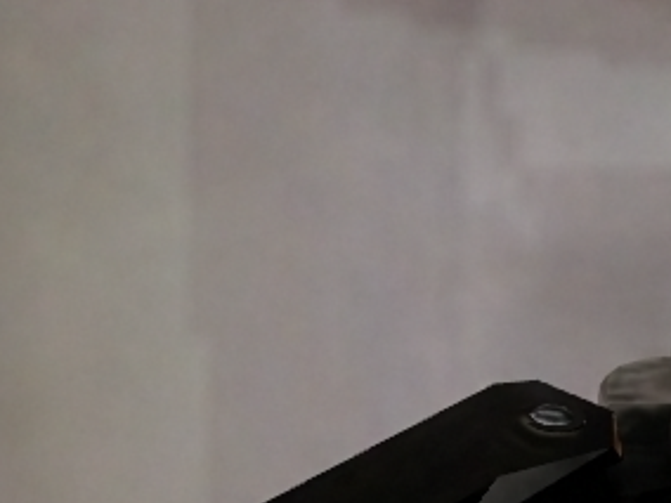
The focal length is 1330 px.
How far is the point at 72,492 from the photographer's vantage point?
373 millimetres

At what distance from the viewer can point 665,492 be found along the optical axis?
0.379ft

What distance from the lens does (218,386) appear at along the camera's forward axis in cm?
32.0

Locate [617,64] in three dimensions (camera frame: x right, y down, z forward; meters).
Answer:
(0.049, -0.032, 0.226)

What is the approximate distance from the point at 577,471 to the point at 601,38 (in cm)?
12.9

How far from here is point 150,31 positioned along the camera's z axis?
287 millimetres

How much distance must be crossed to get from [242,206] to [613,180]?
0.090 meters

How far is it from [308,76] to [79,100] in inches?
2.62

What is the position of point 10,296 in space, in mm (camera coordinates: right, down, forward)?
(-83, 11, 353)

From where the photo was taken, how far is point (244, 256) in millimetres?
298

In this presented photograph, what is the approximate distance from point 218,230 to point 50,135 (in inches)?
1.97

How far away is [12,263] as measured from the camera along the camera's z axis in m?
0.347

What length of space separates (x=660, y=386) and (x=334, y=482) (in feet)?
0.137

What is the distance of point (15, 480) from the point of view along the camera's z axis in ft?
1.268

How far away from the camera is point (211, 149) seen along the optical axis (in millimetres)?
290

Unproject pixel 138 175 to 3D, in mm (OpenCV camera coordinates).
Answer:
(-44, -17, 307)

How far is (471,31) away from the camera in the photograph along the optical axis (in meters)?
0.240
